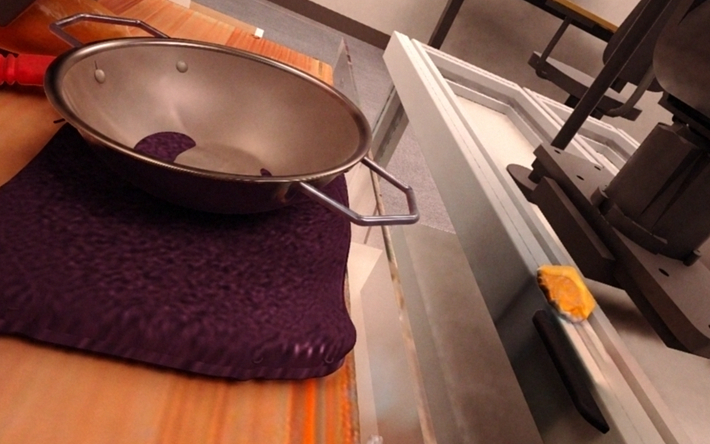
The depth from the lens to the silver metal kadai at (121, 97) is 17.3 cm.
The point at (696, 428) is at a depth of 26.3 cm.
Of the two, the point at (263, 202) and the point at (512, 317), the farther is the point at (512, 317).
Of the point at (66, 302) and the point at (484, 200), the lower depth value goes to the point at (66, 302).
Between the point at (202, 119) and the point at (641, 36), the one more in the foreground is the point at (202, 119).
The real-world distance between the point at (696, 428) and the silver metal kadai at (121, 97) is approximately 33.6 cm.
